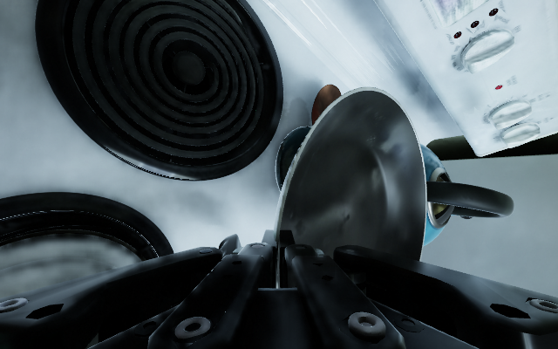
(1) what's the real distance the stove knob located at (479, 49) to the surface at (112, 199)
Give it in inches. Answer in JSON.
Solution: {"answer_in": 18}
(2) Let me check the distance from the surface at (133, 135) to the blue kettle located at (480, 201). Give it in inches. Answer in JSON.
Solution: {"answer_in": 15}
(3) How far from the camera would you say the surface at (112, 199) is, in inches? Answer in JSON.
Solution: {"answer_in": 8}
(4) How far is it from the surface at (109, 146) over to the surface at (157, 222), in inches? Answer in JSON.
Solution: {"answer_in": 3}
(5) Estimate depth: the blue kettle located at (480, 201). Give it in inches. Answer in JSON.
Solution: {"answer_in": 11}
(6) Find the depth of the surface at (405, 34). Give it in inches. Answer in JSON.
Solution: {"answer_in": 12}
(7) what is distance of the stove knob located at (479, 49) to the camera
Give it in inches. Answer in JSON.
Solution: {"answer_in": 12}
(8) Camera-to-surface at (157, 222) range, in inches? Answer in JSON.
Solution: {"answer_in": 9}
